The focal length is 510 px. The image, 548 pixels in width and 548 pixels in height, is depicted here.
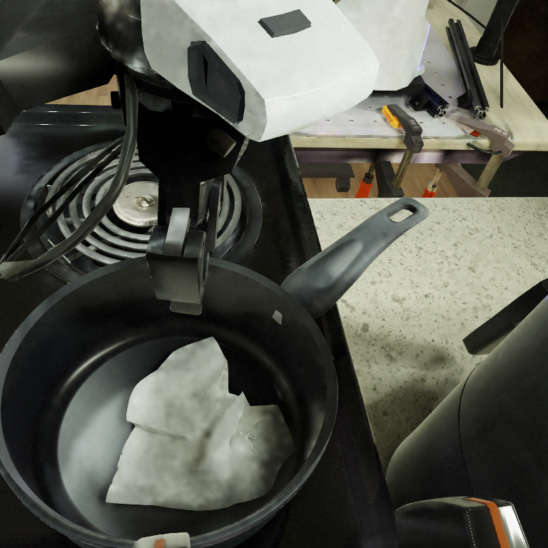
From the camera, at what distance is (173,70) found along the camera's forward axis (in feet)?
0.660

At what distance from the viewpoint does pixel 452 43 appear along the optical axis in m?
1.025

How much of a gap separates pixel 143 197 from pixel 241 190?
0.104 meters

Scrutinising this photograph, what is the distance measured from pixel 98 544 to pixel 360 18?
769 millimetres

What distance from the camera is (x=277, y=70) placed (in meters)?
0.182

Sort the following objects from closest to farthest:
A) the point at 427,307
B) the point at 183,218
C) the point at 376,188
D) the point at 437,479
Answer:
the point at 183,218 → the point at 437,479 → the point at 427,307 → the point at 376,188

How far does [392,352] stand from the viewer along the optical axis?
0.504m

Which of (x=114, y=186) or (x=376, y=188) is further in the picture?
(x=376, y=188)

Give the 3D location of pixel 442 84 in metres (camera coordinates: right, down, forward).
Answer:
(0.306, -0.345, 0.932)

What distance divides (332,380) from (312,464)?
0.175 ft

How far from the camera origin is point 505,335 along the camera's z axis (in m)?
0.421

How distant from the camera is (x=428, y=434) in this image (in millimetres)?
335

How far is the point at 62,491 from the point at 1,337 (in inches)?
5.81

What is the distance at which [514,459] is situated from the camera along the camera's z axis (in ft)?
0.768

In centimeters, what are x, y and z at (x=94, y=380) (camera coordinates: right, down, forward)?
(-13.1, 7.8, 37.4)

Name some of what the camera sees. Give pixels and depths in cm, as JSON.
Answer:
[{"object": "white cloth", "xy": [170, 454], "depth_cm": 33.4}]

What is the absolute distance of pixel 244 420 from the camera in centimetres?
32.7

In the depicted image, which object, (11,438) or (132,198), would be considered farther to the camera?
(132,198)
